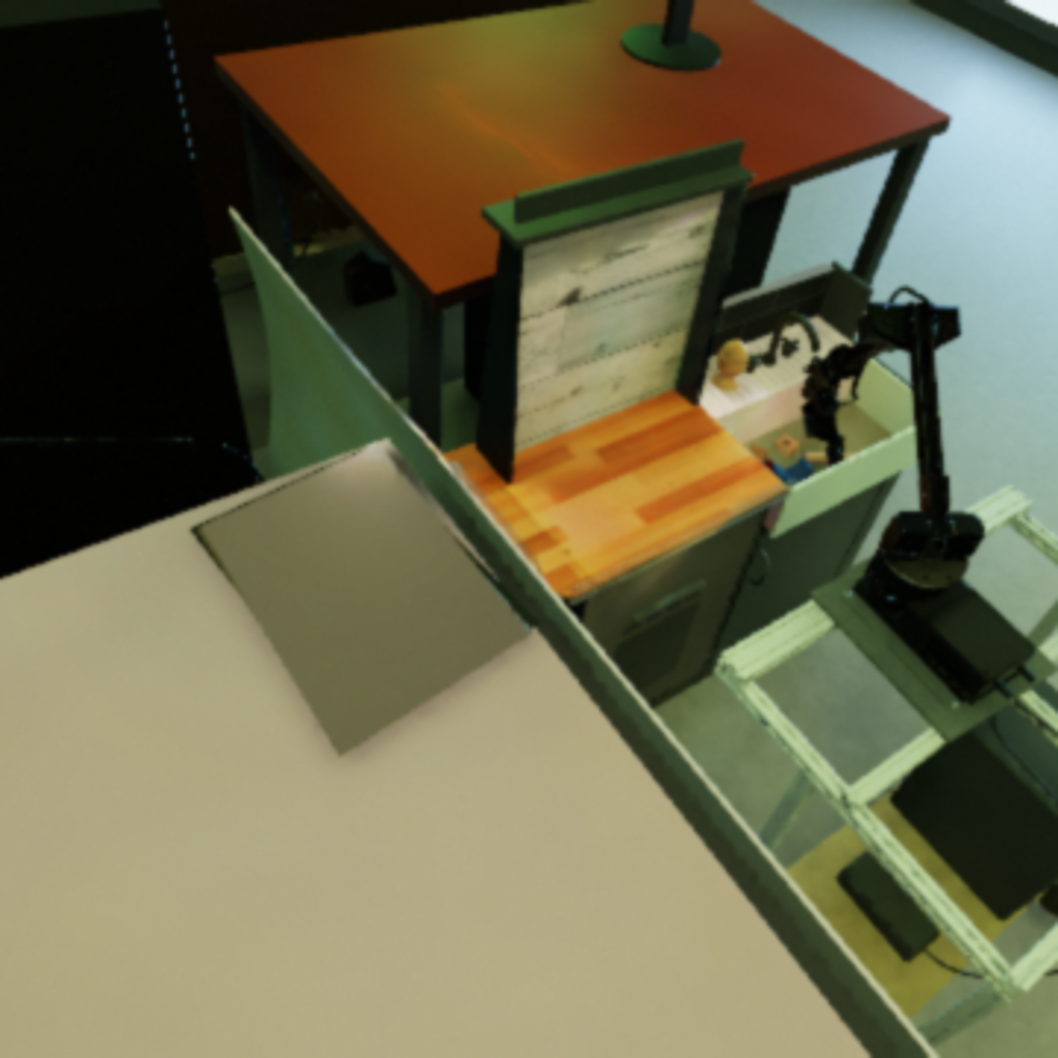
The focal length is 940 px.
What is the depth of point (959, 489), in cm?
217.8
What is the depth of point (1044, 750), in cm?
122.2
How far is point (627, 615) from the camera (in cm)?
134.1
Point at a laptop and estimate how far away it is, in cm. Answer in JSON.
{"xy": [365, 553], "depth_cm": 94.3}
